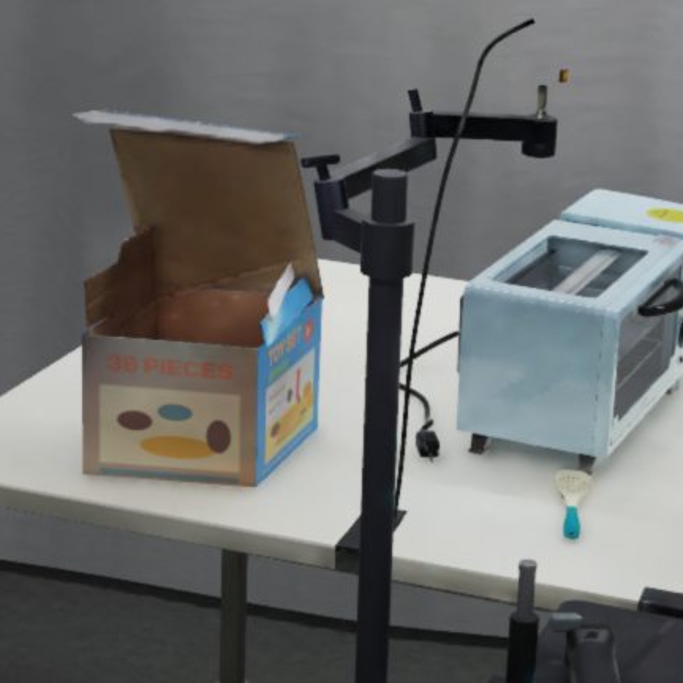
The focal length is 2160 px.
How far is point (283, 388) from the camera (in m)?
2.393
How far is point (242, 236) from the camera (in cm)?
245.4
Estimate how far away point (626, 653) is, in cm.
203.4
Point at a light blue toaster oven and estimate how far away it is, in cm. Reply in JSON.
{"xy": [562, 337], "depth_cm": 239.8}
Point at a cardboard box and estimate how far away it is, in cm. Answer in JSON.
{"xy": [206, 411], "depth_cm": 232.6}
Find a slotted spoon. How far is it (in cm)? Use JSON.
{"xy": [579, 484], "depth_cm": 240.2}
